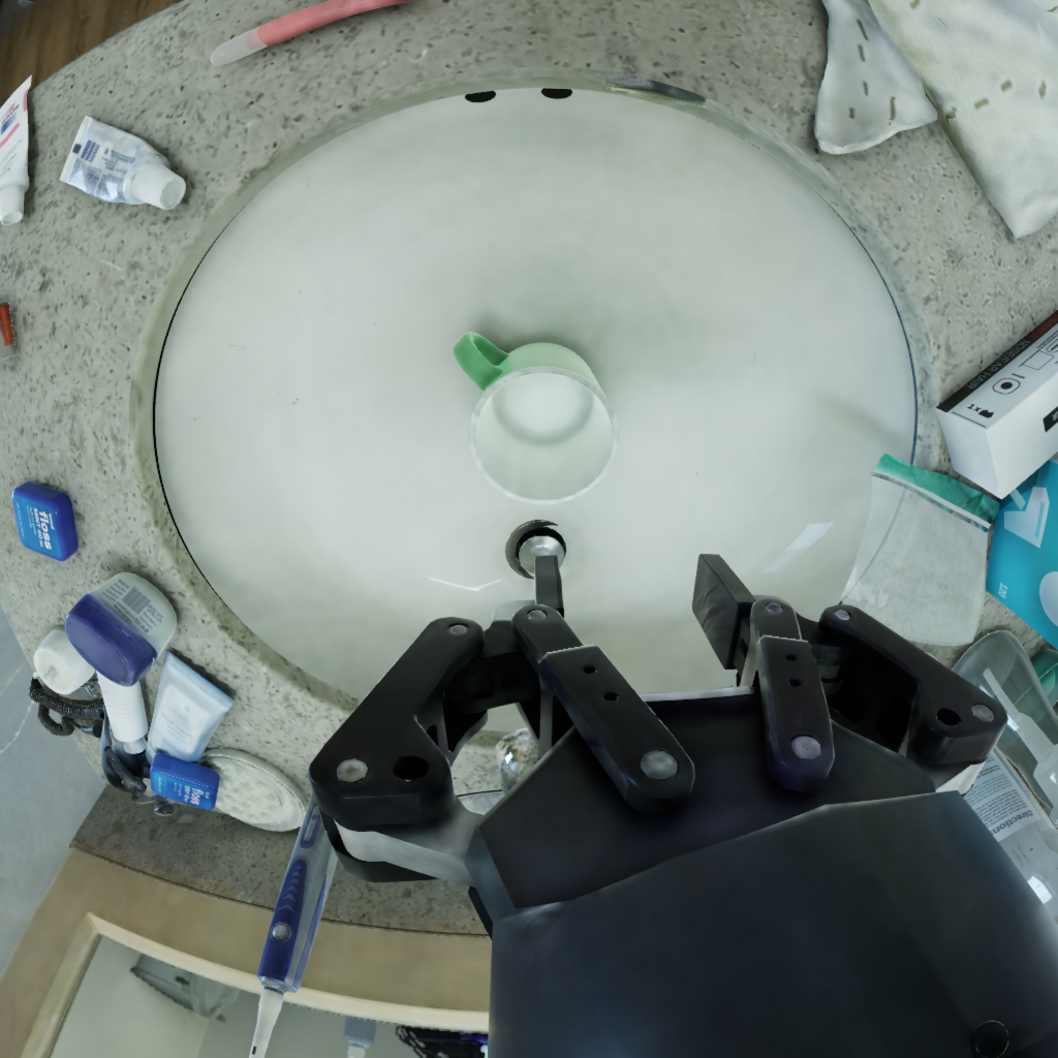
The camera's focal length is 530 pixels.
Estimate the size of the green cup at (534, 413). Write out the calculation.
Actual span ≈ 7.0 cm
Edge pixels: (470, 425), (608, 400)
Span in the image = √((608 - 470)² + (425 - 400)²) = 140 px
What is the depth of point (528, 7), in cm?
14.3
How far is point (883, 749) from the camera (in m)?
0.078
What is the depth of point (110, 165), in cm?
15.3
